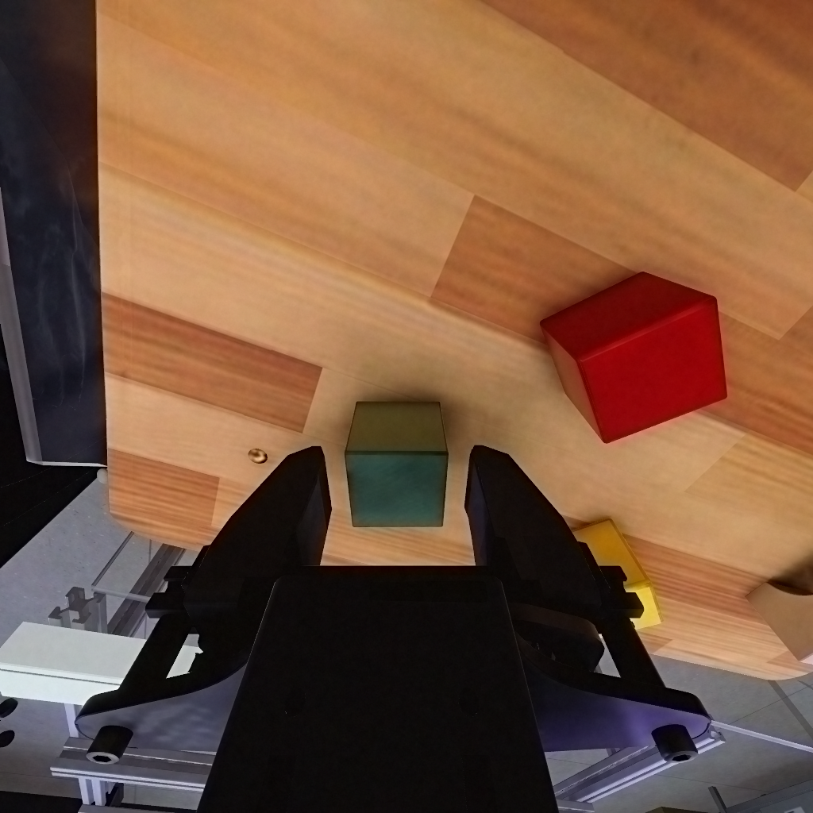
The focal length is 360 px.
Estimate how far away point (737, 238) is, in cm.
9.7
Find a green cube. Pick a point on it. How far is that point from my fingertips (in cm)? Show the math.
Where the fingertips would meet: pixel (398, 473), depth ≈ 11.6 cm
Green cube: pixel (391, 479), depth ≈ 10.3 cm
Ahead = object depth − fingertip depth = 10.3 − 11.6 = -1.3 cm
Right of the fingertips ≈ -0.2 cm
Down from the fingertips ≈ -0.1 cm
Total distance = √(ahead² + right² + down²) = √((-1.3)² + (-0.2)² + (-0.1)²) = 1.3 cm
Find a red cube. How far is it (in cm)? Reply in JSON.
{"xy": [605, 356], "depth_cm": 8.4}
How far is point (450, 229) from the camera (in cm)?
9.6
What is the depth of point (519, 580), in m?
0.07
